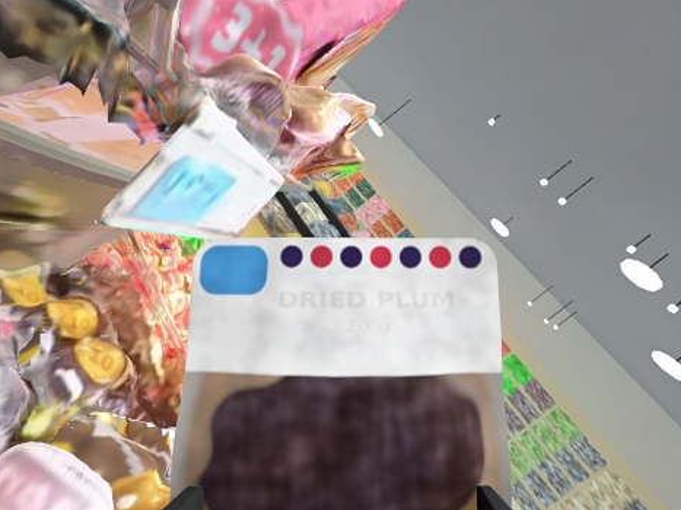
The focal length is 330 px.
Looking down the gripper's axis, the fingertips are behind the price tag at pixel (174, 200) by 5.8 cm.
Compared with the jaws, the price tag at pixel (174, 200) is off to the left.
